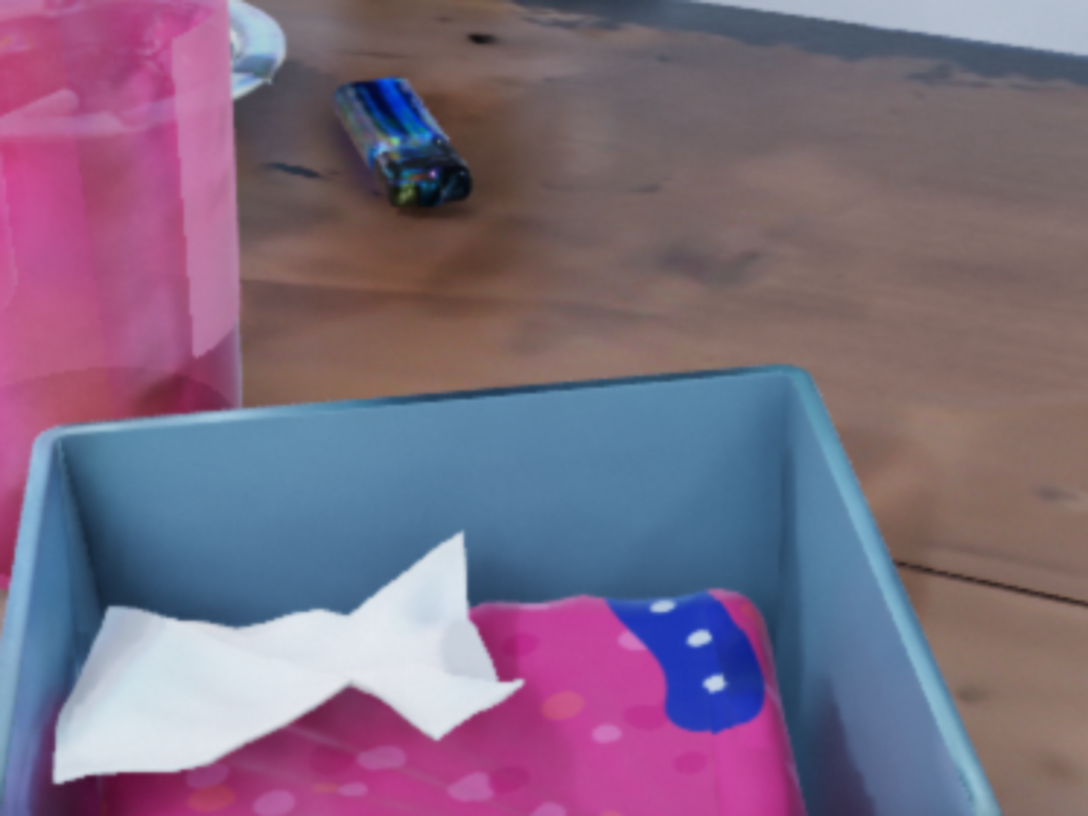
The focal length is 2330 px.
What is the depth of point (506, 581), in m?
0.376
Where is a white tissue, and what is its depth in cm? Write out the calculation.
Location: (138, 718)
Edge pixels: (58, 719), (475, 629)
Size in pixels = √((475 − 58)² + (719 − 629)²) = 427 px
Real size ≈ 5.6 cm
Distance = focal length × real size ÷ size in pixels = 2330 × 5.6 ÷ 427 = 30.6 cm
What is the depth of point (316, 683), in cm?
31.0
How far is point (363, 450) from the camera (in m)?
0.359
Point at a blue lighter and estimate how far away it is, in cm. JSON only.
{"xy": [415, 173], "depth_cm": 60.9}
